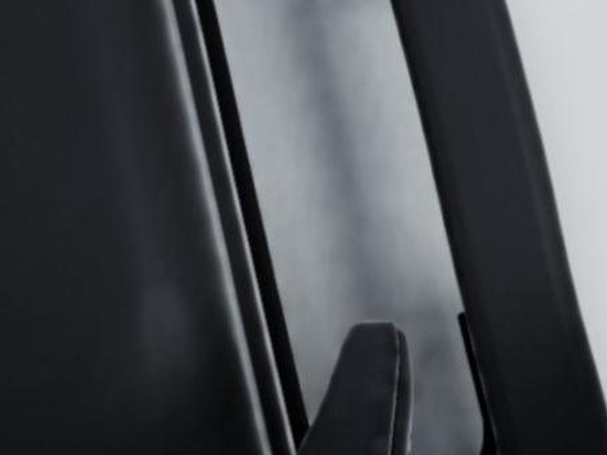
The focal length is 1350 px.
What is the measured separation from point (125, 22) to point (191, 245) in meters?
0.026

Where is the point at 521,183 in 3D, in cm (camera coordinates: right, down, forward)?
(2.6, -0.5, 16.0)

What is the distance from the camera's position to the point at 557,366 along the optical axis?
155mm

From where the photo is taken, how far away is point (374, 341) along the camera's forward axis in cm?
12.8

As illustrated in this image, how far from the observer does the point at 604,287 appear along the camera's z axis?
0.636 ft

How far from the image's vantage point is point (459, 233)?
0.524 feet

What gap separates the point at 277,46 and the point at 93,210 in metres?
0.067

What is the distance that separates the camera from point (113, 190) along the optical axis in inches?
5.77

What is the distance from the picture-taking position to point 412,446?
0.194 m

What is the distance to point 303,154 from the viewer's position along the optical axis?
0.203m

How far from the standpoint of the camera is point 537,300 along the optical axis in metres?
0.157

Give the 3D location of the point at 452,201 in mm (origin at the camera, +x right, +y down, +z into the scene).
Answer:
(18, -3, 161)

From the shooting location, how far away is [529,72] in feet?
0.657

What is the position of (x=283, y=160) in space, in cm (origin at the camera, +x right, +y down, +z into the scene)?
(-0.3, -1.0, 20.3)
